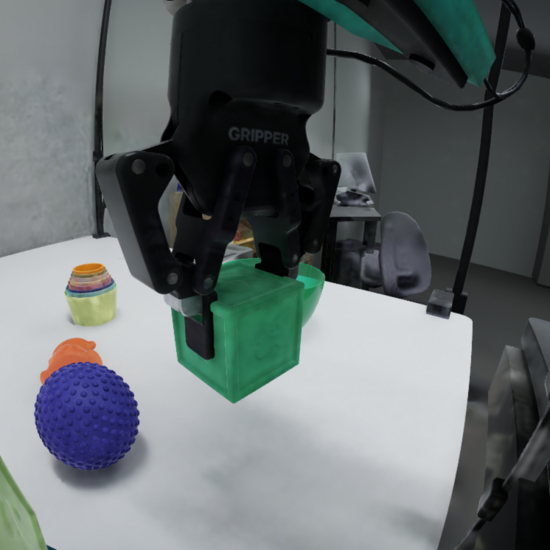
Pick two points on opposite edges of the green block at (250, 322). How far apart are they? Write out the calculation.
Actual span ≈ 8.1 cm
Edges: (190, 372), (300, 281)
Span in the image = √((300 - 190)² + (372 - 281)²) = 143 px
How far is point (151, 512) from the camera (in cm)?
20.3
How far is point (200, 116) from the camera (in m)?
0.121
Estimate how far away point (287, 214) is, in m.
0.167
